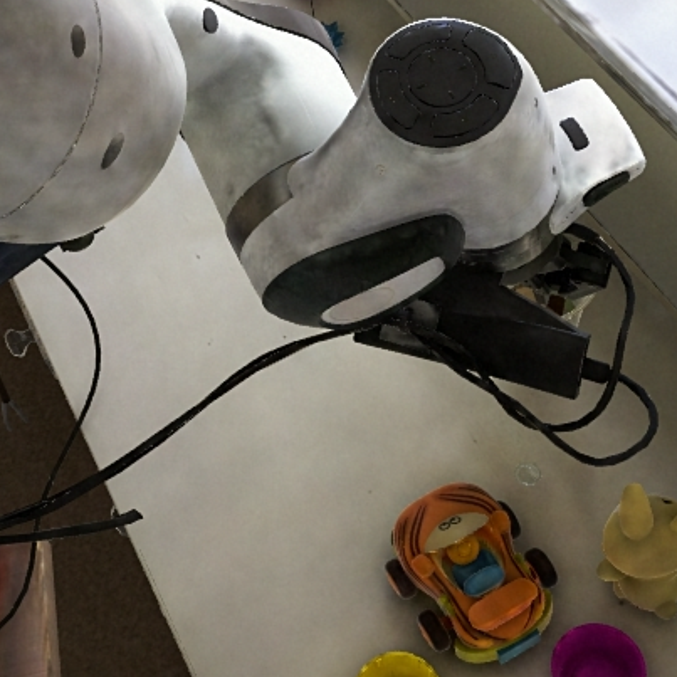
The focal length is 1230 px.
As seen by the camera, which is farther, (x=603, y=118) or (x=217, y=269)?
(x=217, y=269)

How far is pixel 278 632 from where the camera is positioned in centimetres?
88.6

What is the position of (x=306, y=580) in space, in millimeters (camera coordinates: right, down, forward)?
(-24, 176, 904)

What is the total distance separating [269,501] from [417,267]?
0.37 m

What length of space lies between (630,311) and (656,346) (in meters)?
0.28

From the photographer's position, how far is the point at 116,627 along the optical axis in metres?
1.83

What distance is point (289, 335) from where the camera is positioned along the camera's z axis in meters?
1.02

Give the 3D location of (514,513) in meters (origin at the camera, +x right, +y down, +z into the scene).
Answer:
(0.128, 0.127, 0.912)

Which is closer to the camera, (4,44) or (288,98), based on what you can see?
(4,44)

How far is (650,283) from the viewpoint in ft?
3.25

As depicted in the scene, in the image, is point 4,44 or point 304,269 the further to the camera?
point 304,269

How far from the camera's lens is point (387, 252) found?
60.6 cm

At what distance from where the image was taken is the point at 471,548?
33.35 inches

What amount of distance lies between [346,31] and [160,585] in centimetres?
59.0

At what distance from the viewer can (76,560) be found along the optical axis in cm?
189.7

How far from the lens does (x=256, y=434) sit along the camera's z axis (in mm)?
976

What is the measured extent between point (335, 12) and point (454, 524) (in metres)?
0.60
